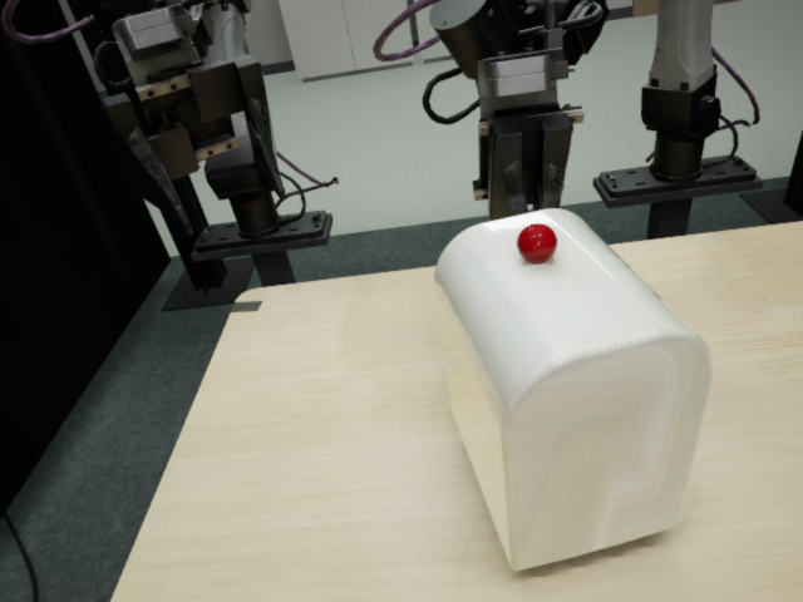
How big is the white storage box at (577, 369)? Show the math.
Real size: about 23.7 cm
Endpoints: (533, 212), (626, 541)
Apparent size = sqrt((626 - 533)^2 + (541 - 212)^2) = 342 px
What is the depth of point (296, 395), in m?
0.601
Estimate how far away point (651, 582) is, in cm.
39.5
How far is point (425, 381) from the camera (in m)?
0.589
